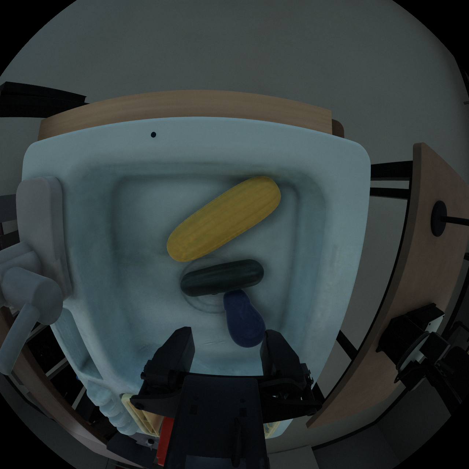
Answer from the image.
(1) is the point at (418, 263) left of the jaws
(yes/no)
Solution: no
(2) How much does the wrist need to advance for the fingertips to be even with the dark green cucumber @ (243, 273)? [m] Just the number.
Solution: 0.026
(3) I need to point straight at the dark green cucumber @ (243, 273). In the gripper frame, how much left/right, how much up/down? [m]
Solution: right by 0.012 / up by 0.045
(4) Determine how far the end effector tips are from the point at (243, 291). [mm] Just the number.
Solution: 45
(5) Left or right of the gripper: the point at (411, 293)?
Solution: right
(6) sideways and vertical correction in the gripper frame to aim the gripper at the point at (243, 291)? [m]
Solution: right by 0.013 / up by 0.023
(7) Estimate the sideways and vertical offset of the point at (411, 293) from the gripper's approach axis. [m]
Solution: right by 0.359 / down by 0.065
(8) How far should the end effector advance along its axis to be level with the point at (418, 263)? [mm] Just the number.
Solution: 119
